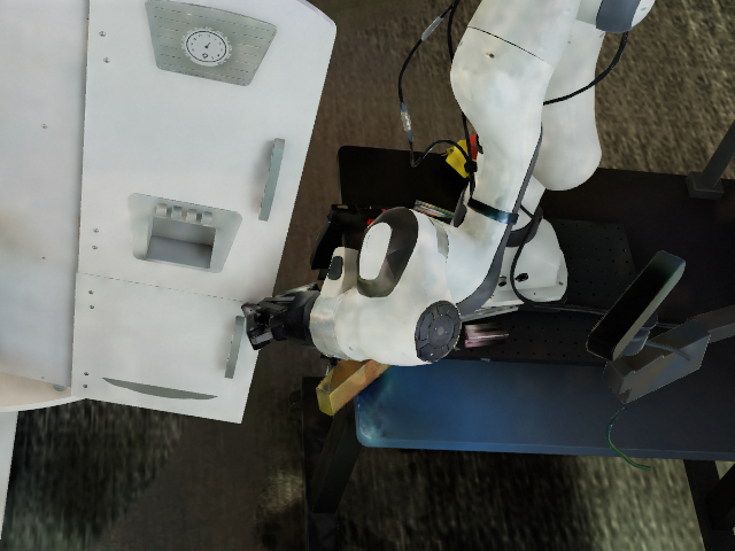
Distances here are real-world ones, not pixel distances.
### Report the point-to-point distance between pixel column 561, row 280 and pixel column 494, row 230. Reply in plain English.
Looks like 58 centimetres.

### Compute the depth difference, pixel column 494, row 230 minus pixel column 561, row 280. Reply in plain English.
Depth difference is -56 centimetres.

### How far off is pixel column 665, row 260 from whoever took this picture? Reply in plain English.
Approximately 140 centimetres.

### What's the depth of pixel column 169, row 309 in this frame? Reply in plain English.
164 centimetres, roughly.

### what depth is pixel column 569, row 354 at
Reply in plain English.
Maybe 197 centimetres.

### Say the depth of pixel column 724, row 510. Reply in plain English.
270 centimetres.

